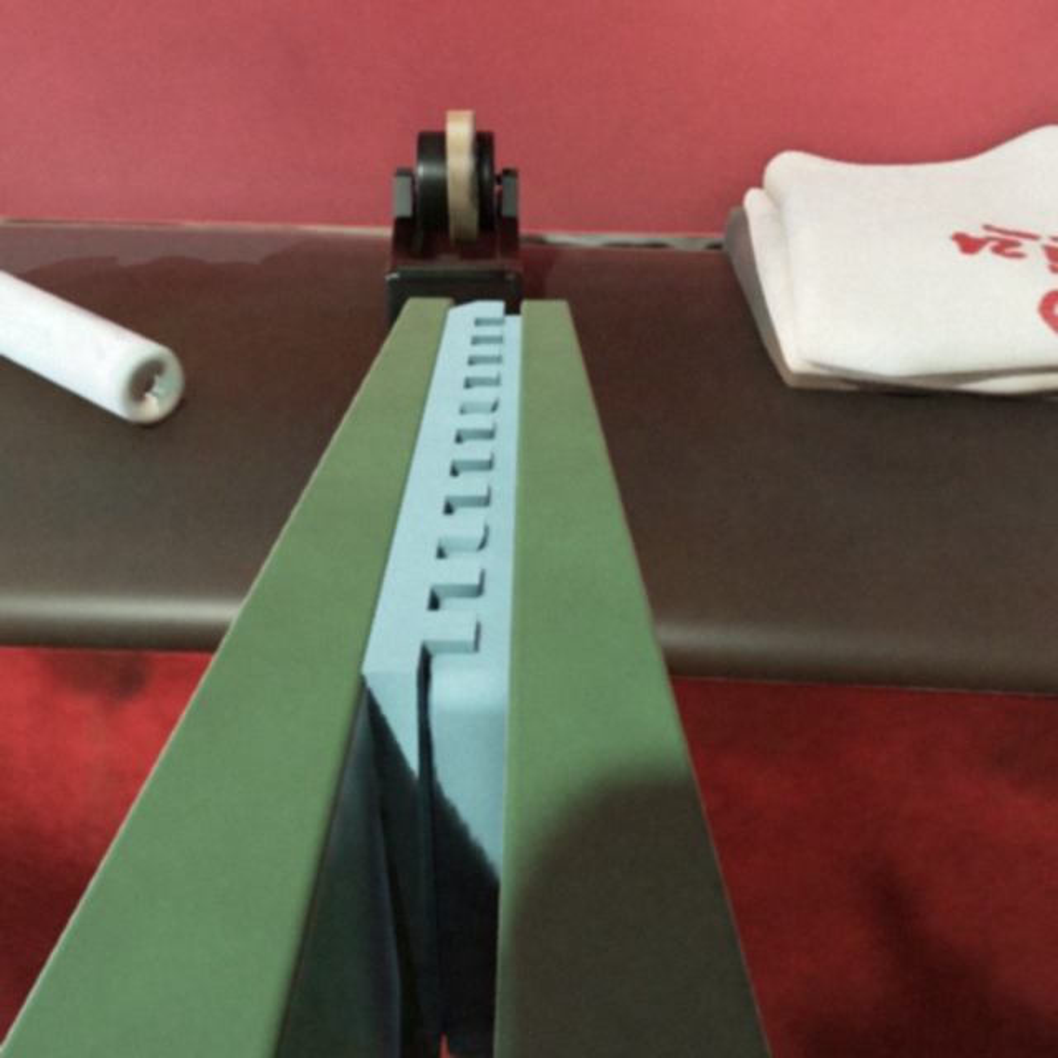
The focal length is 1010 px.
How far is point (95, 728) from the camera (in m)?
0.587
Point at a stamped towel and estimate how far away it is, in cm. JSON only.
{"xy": [962, 288], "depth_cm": 62.5}
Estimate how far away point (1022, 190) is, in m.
0.737
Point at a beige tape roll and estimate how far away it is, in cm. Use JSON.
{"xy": [467, 146], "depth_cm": 68.9}
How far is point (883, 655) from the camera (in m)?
0.524
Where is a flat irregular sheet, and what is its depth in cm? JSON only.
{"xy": [147, 245], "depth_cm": 82.3}
